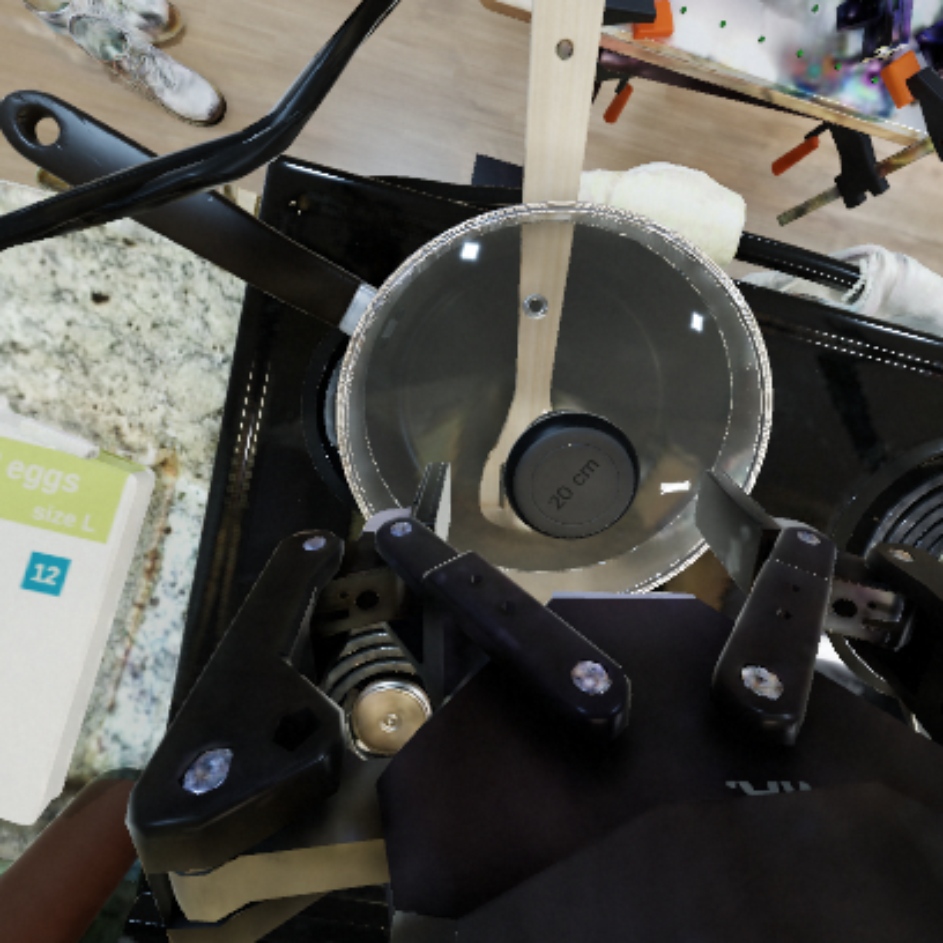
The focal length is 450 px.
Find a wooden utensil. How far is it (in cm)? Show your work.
Location: (555, 79)
Endpoints: (527, 87), (591, 90)
Size in the image = √((591 − 527)² + (90 − 87)²) = 64 px
Actual size ≈ 2.6 cm
Distance = focal length × actual size ÷ size in the image = 450 × 2.6 ÷ 64 = 18.3 cm
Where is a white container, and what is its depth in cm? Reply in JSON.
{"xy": [17, 495], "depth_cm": 32.2}
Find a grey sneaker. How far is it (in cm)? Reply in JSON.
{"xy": [176, 88], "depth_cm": 106.0}
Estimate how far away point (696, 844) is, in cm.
3.4
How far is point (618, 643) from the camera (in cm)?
8.1
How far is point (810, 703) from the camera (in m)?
0.07
